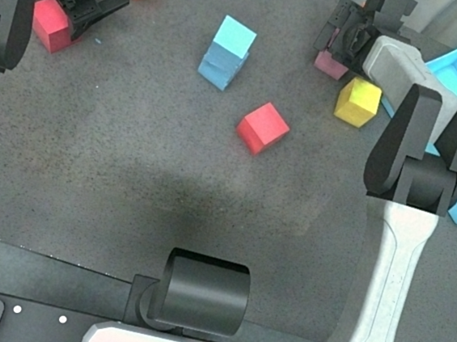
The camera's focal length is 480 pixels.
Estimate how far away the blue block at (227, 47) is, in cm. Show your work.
Physical span ≈ 8.3 cm
Edge pixels: (217, 67), (241, 25)
Span in pixels = √((241 - 217)² + (67 - 25)²) = 48 px
Depth = focal length × physical span / span in pixels = 480 × 8.3 / 48 = 83.0 cm
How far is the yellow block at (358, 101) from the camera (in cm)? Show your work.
Physical span ≈ 8.6 cm
Edge pixels: (348, 122), (368, 82)
Span in pixels = √((368 - 348)² + (122 - 82)²) = 45 px
Depth = focal length × physical span / span in pixels = 480 × 8.6 / 45 = 91.7 cm
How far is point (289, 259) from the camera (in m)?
0.843
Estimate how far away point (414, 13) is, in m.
1.061
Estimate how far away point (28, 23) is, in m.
0.468
